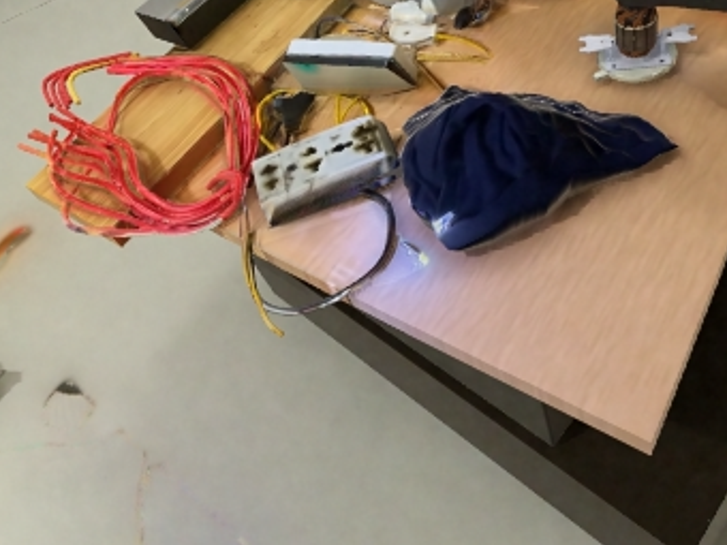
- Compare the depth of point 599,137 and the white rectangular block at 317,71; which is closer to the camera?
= point 599,137
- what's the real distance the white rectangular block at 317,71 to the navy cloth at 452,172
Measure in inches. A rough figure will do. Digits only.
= 8
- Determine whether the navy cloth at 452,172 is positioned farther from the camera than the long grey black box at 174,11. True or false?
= False
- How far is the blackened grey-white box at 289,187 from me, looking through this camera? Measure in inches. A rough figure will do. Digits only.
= 20
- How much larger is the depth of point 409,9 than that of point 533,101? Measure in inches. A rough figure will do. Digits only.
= 5
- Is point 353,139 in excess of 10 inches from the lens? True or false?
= True
